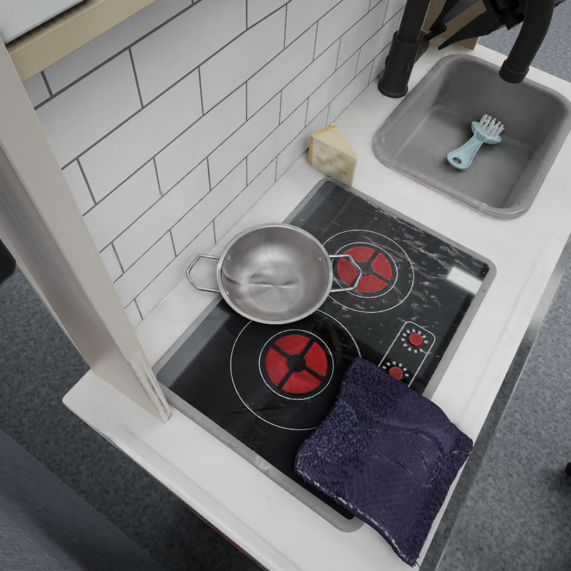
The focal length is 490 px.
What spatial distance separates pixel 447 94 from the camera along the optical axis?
666mm

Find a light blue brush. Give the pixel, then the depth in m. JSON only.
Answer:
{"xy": [482, 131], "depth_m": 0.633}

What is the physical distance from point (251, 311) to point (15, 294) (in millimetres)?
932

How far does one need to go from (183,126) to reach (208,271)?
0.501ft

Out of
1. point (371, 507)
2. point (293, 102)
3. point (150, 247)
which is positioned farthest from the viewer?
point (293, 102)

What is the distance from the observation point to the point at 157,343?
402 mm

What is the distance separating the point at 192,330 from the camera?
0.405m

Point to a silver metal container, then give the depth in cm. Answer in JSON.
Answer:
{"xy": [255, 284], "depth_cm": 43.2}

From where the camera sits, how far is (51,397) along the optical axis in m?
1.011

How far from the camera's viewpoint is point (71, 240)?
0.170m

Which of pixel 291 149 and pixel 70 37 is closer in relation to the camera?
pixel 70 37

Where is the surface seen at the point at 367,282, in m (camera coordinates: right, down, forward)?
(0.075, -0.003, 0.441)

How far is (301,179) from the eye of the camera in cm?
50.7

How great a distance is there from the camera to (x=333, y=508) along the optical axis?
13.46 inches

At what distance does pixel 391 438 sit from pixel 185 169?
24.4cm

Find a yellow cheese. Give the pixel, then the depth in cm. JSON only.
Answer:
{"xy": [327, 149], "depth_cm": 48.6}

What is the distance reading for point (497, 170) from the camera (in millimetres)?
623

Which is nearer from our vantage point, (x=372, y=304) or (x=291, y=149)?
(x=372, y=304)

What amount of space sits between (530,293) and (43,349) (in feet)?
3.222

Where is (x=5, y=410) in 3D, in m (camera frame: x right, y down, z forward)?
(-0.570, 0.255, 0.990)

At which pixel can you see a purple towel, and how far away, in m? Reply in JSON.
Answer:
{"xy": [405, 461], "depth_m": 0.343}
